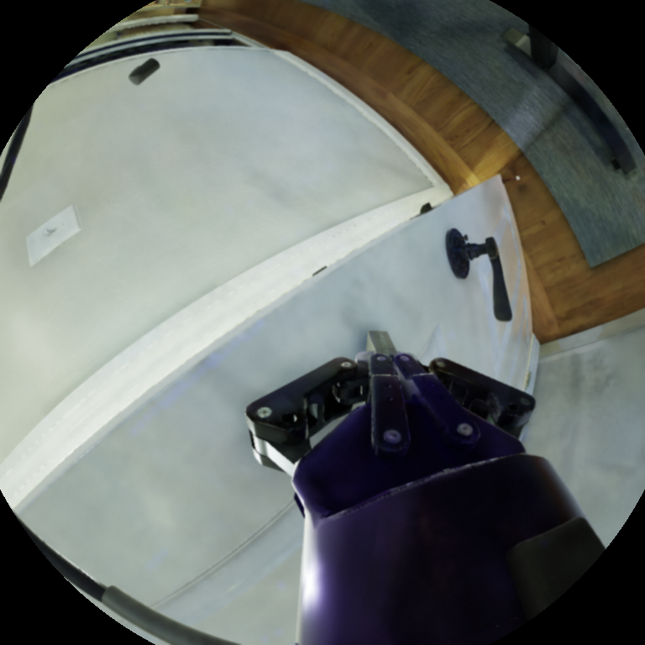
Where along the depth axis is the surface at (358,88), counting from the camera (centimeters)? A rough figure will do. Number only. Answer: 87
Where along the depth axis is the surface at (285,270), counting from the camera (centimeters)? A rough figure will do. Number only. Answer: 43
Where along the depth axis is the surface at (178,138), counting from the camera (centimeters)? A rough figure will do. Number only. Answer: 42
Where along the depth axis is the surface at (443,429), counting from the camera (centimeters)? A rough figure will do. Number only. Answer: 7
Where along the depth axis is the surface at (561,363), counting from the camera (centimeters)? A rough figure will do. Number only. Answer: 76
